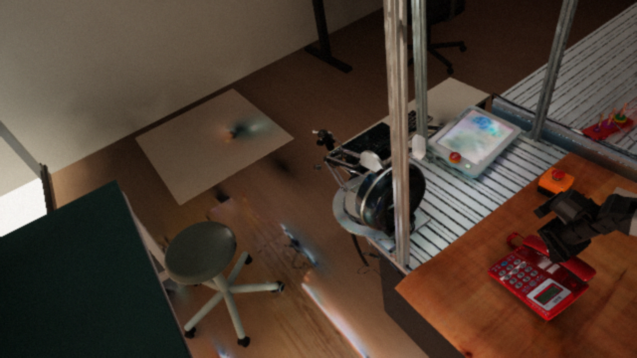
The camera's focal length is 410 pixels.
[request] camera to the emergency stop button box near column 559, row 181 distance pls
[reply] 1.34 m.
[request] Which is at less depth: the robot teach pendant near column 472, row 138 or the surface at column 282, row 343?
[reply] The robot teach pendant near column 472, row 138.
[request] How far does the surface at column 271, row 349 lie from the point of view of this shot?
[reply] 1.95 m.
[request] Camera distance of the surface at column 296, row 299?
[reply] 2.11 m.
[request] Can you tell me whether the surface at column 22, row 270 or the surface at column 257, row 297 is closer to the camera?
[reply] The surface at column 22, row 270.
